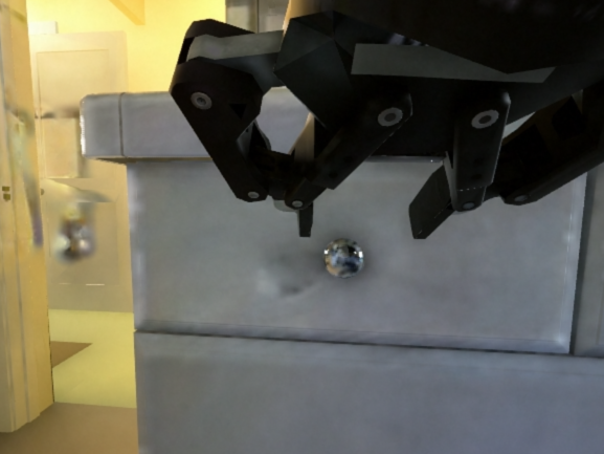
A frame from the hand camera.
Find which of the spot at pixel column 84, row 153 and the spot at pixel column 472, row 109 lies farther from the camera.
The spot at pixel column 84, row 153
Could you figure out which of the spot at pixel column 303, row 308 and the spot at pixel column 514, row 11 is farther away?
The spot at pixel column 303, row 308
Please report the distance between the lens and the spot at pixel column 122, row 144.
22.8 centimetres
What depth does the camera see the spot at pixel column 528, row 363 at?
22.9 centimetres
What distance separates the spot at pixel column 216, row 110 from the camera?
7.7 centimetres
